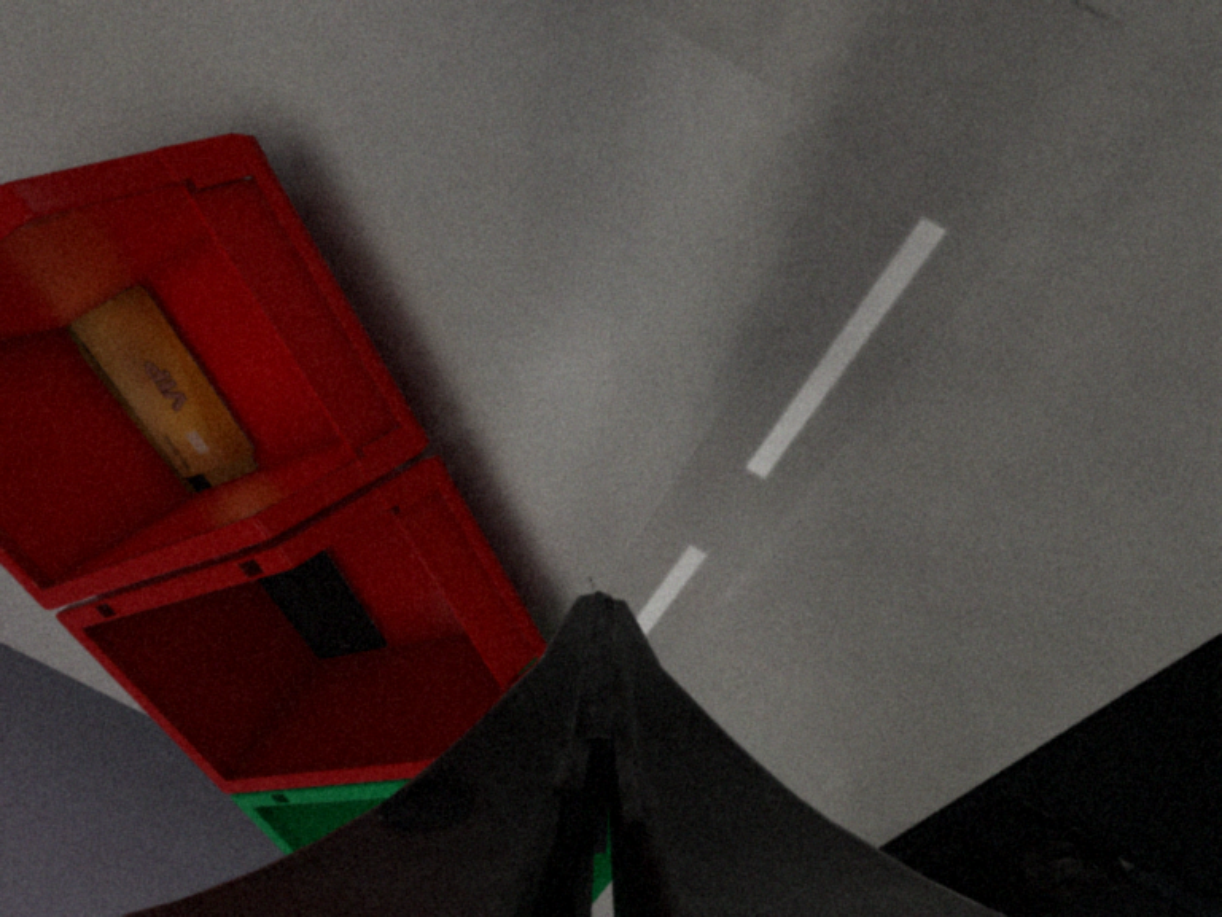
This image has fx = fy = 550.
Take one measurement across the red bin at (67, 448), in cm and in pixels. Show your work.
Actual size ≈ 12.4 cm
Edges: (104, 160), (231, 552)
Size in pixels = √((231 - 104)² + (552 - 160)²) = 412 px
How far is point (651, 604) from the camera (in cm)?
26.9
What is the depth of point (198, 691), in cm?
27.1
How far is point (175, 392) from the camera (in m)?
0.262
